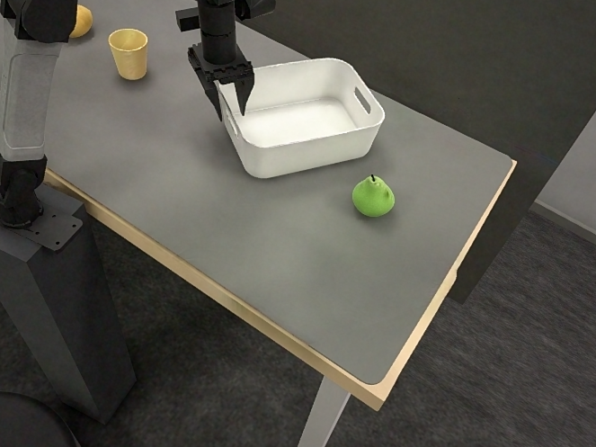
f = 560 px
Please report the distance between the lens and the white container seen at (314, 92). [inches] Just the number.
46.1
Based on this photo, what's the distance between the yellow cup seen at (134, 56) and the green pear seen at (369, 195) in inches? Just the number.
21.7
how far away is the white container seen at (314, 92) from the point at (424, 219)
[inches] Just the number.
14.5
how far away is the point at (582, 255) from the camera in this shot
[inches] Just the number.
80.1
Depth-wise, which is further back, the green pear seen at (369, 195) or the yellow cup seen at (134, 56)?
yellow cup
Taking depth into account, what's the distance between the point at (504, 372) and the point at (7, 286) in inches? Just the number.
55.2
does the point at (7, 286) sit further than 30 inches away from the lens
yes
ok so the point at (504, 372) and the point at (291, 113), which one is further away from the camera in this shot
point at (504, 372)
